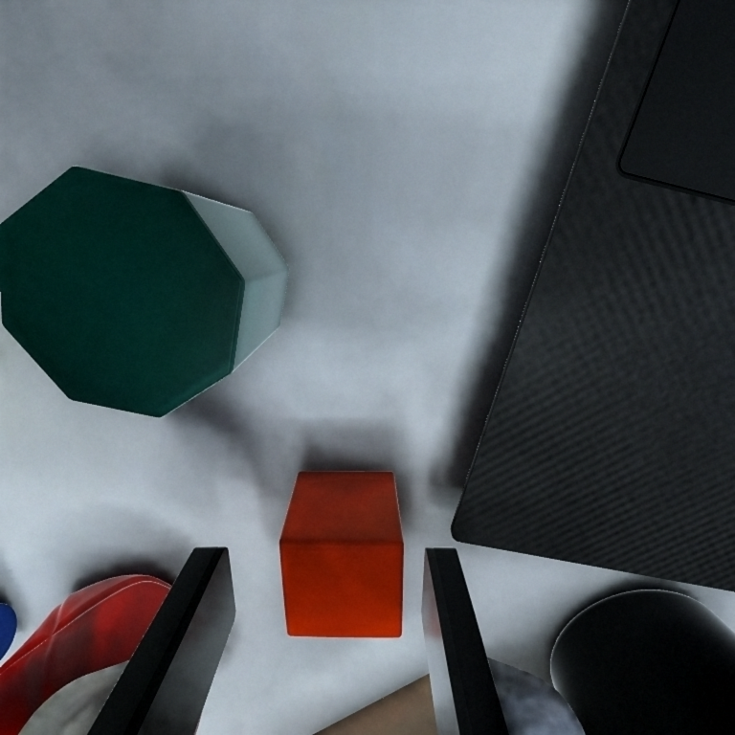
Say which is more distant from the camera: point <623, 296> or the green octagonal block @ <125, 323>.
point <623, 296>
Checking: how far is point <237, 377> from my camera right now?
roughly 0.107 metres
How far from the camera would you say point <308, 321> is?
roughly 0.102 metres
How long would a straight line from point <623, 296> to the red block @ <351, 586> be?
roughly 0.092 metres
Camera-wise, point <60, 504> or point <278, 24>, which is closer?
point <278, 24>
